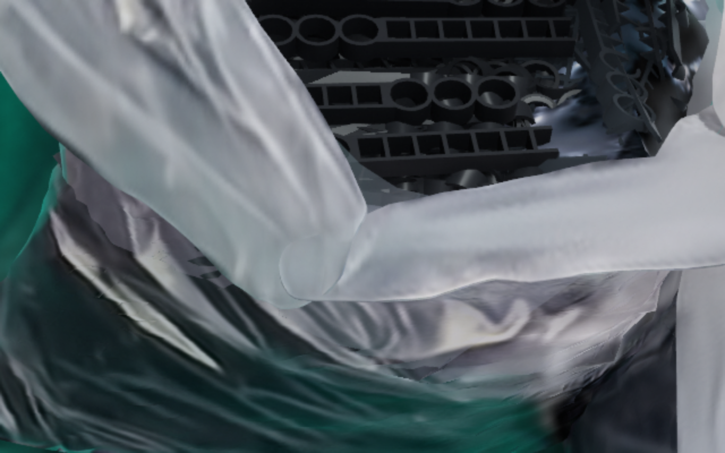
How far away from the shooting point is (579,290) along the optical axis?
36.9 centimetres

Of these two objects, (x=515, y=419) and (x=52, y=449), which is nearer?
(x=515, y=419)

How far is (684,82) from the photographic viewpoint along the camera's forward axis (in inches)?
16.60

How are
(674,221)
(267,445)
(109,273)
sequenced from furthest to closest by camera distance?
(267,445), (109,273), (674,221)

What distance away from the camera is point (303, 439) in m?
0.436

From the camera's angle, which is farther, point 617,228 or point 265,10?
point 265,10

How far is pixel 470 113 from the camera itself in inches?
15.63

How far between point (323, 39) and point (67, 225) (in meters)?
0.068

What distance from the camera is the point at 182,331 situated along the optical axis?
1.346 feet

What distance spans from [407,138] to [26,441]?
5.13 inches

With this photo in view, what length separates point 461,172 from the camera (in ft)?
1.271

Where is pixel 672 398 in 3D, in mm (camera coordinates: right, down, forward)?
(64, 36, 399)

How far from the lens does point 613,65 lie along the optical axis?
40.8cm

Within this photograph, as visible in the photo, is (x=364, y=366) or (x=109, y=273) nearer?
(x=364, y=366)

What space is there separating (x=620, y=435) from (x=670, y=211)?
95mm

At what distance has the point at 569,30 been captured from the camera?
0.416m

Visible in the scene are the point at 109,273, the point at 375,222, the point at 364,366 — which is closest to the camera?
the point at 375,222

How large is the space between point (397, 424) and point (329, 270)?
121 millimetres

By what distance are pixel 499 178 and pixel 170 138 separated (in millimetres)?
83

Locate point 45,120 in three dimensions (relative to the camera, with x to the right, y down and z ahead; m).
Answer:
(-0.058, -0.019, 0.352)

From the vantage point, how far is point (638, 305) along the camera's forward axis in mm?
375

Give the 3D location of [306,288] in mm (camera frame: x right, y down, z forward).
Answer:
(-9, 10, 305)
